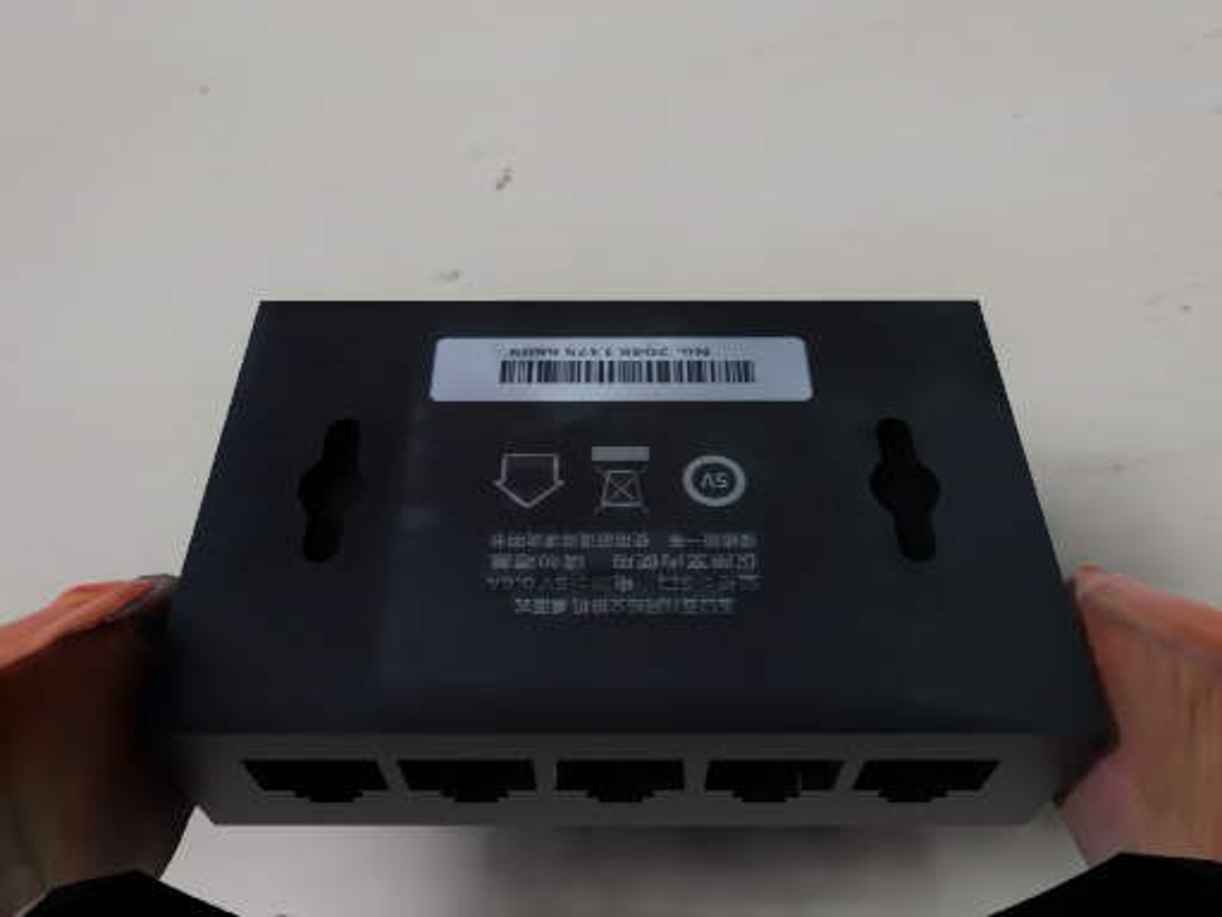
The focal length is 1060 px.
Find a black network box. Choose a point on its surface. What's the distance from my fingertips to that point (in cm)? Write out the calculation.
Where the fingertips would meet: pixel (620, 659), depth: about 10.8 cm
Black network box: pixel (889, 564), depth: about 9.9 cm
Forward = object depth - fingertip depth = 9.9 - 10.8 = -0.9 cm
Right of the fingertips: about 2.5 cm
Down from the fingertips: about -1.1 cm
Straight-line distance = sqrt(forward^2 + right^2 + down^2) = sqrt((-0.9)^2 + 2.5^2 + (-1.1)^2) = 2.9 cm
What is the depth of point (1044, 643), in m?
0.094
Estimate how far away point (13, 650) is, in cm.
7.9
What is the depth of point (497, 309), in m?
0.120
